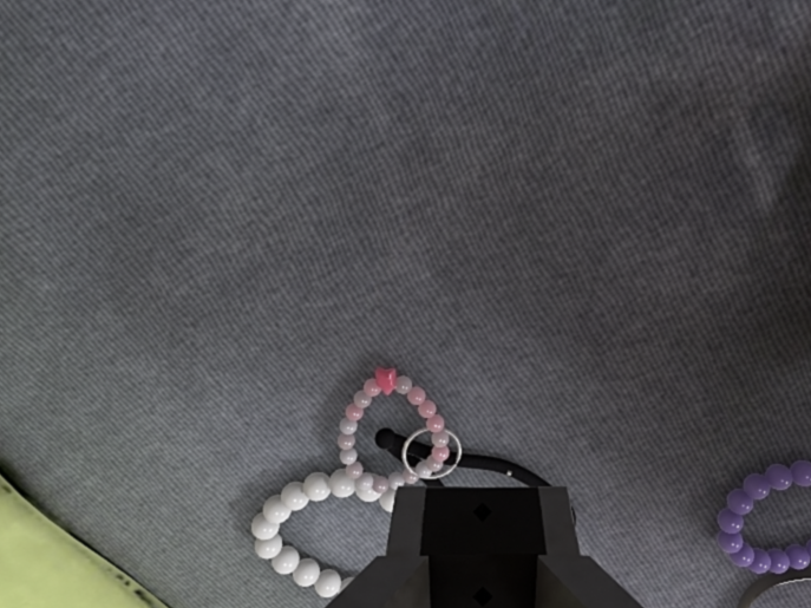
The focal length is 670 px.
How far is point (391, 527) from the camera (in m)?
0.10
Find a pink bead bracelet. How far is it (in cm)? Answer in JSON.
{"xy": [418, 394], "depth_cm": 24.1}
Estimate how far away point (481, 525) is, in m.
0.10
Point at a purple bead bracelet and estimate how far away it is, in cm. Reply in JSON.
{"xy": [752, 559], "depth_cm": 26.7}
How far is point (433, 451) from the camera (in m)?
0.25
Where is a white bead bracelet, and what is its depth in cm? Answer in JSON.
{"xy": [270, 537], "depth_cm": 27.1}
